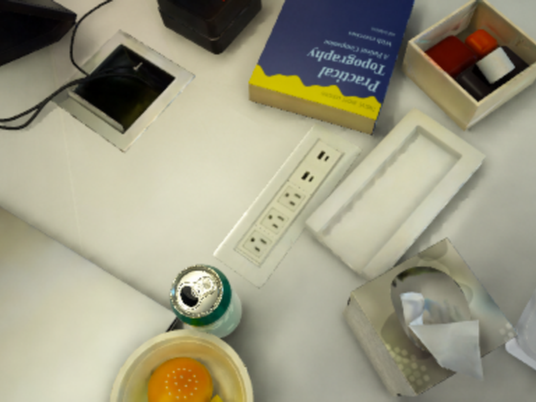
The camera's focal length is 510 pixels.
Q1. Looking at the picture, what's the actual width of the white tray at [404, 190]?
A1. Approximately 11cm.

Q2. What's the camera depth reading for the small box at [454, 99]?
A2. 67cm.

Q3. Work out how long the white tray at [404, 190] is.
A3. 22cm.

